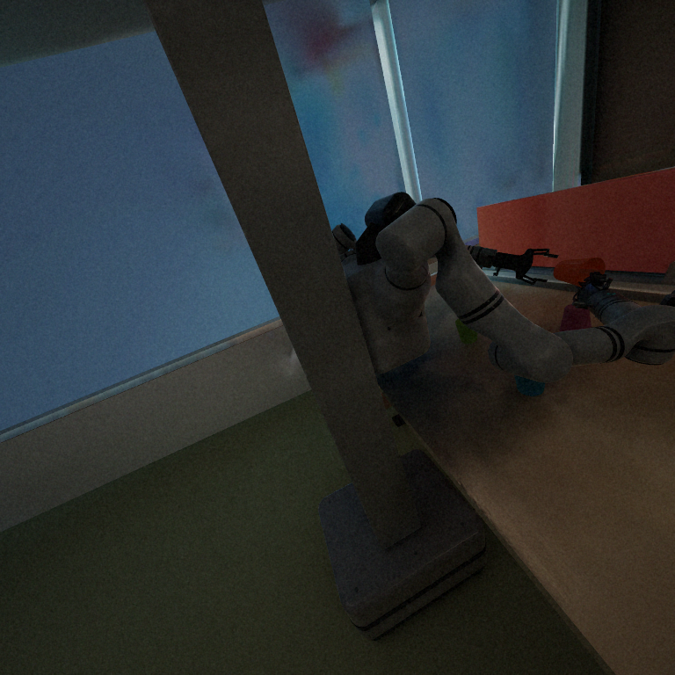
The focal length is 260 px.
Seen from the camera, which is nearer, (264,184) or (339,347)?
(264,184)

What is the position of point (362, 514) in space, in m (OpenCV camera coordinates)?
(0.097, 0.685, 0.987)

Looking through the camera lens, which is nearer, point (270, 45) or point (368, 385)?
point (270, 45)

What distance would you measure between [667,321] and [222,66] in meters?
0.75

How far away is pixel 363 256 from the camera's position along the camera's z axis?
24.05 inches

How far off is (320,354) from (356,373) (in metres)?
0.10

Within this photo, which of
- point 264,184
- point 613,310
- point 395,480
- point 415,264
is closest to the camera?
point 415,264

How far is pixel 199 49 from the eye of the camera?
358 millimetres

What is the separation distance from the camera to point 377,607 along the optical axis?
0.78m

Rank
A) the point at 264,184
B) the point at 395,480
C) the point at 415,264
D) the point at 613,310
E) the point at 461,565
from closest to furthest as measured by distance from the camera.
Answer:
the point at 415,264 → the point at 264,184 → the point at 613,310 → the point at 395,480 → the point at 461,565

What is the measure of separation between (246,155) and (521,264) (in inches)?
30.52

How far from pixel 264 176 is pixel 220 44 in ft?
0.55

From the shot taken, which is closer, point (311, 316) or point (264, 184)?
point (264, 184)

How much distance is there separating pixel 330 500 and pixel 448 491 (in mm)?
474

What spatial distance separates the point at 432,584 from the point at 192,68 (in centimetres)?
137.8

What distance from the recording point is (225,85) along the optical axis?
0.38 metres

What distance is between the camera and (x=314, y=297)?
20.25 inches

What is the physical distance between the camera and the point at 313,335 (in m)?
0.54

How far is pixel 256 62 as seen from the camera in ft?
1.25

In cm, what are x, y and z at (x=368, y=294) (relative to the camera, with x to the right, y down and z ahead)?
(6.8, -9.2, 55.3)

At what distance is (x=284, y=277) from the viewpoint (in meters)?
0.48

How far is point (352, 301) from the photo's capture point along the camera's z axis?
541mm

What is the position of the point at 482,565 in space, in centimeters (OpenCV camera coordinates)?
(51.2, 80.3, 89.9)
